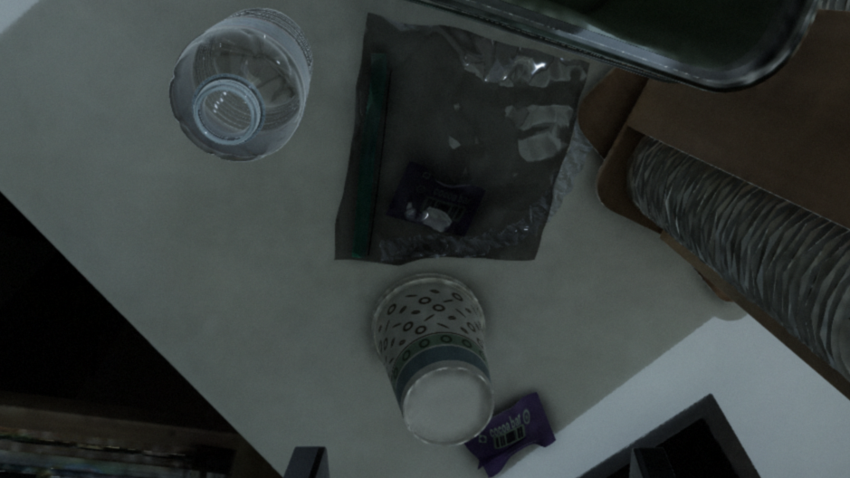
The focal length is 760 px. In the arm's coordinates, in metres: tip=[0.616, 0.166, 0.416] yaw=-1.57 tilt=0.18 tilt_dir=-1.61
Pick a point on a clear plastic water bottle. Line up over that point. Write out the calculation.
Clear plastic water bottle: pixel (240, 114)
Going straight down, the gripper lands at: (382, 136)
Error right in the picture ≈ -0.088 m
Error up in the picture ≈ 0.022 m
Picture right, in the arm's axes = (cos(yaw), sin(yaw)) = (cos(-1.57), sin(-1.57)) = (0.001, -1.000)
Picture up, in the arm's axes = (-sin(yaw), cos(yaw)) = (1.000, 0.001)
Move = error right * picture right + error up * picture up = -0.088 * (0.001, -1.000) + 0.022 * (1.000, 0.001) = (0.022, 0.088) m
Target = tip + move = (0.616, 0.166) + (0.022, 0.088) = (0.638, 0.254) m
Distance to move = sqrt(0.022^2 + 0.088^2) = 0.091 m
Lined up to begin with (within 0.02 m)? 0.091 >= 0.02, so no
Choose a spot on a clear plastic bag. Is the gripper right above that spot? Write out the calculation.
Clear plastic bag: pixel (462, 180)
Going straight down, the gripper lands at: (382, 136)
Error right in the picture ≈ 0.053 m
Error up in the picture ≈ -0.031 m
Picture right, in the arm's axes = (cos(yaw), sin(yaw)) = (cos(-1.57), sin(-1.57)) = (0.001, -1.000)
Picture up, in the arm's axes = (-sin(yaw), cos(yaw)) = (1.000, 0.001)
Move = error right * picture right + error up * picture up = 0.053 * (0.001, -1.000) + (-0.031) * (1.000, 0.001) = (-0.031, -0.053) m
Target = tip + move = (0.616, 0.166) + (-0.031, -0.053) = (0.585, 0.113) m
Distance to move = sqrt((-0.031)^2 + (-0.053)^2) = 0.061 m
Lined up (within 0.02 m)? 0.061 >= 0.02, so no
